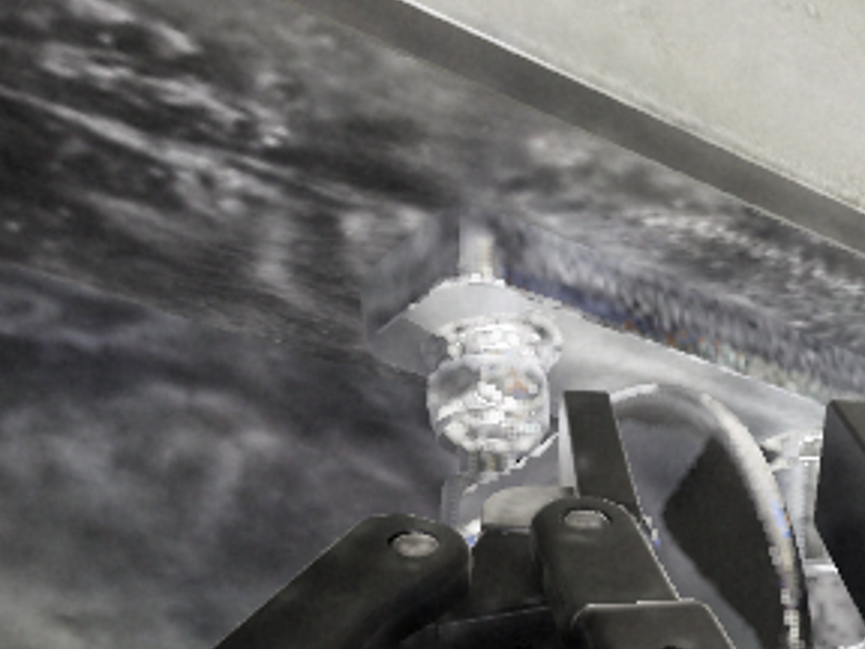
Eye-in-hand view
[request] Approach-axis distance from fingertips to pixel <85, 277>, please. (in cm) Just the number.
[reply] 10.1
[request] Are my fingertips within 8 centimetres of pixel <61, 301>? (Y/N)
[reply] N
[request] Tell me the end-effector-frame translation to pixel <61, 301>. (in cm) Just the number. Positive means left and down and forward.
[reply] (+14.1, +1.1, +9.9)
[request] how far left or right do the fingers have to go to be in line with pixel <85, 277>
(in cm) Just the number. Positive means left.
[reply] +13.5
